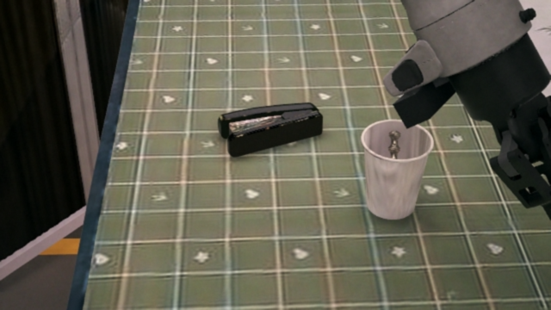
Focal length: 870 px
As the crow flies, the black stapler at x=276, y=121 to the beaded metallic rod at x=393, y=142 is 6 inches.
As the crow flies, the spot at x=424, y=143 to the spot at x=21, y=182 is 44 inches.
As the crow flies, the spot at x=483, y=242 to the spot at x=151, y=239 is 13 inches.
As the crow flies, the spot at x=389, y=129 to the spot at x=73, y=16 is 38 inches.
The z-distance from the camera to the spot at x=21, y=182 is 70 inches.
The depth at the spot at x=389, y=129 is 36 inches.
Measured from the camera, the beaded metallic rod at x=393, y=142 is 36 inches away.
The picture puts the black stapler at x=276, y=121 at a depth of 40 inches.
